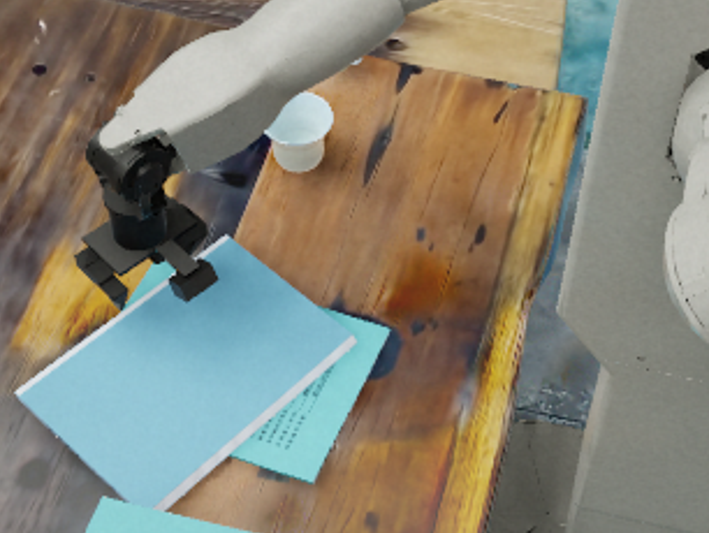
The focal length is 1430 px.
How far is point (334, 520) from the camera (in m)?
1.482
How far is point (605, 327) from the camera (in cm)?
130.0
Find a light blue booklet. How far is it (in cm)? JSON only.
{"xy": [218, 360], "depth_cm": 158.2}
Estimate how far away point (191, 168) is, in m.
1.469
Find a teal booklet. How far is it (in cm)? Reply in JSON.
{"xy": [311, 434], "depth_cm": 154.0}
